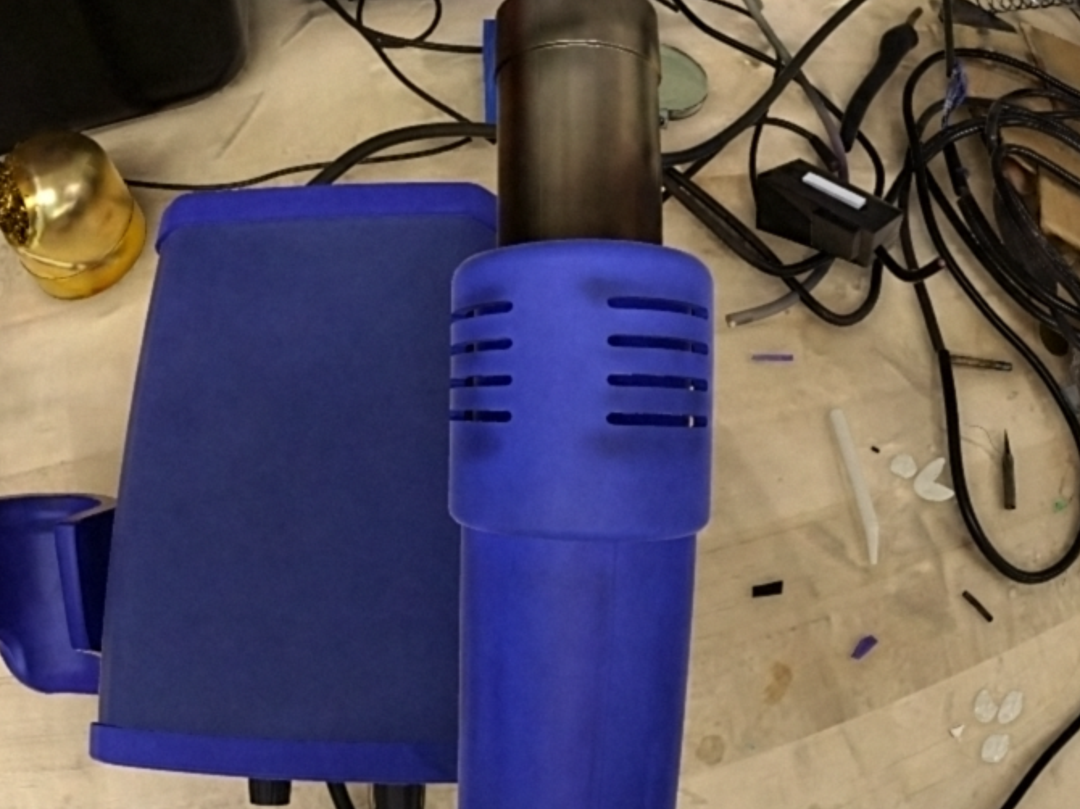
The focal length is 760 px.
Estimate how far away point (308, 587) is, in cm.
15.5
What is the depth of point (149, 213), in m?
0.354
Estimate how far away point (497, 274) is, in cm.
9.1
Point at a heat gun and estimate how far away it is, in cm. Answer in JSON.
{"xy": [550, 601], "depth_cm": 9.0}
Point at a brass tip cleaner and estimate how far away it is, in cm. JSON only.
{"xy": [78, 194], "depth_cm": 28.6}
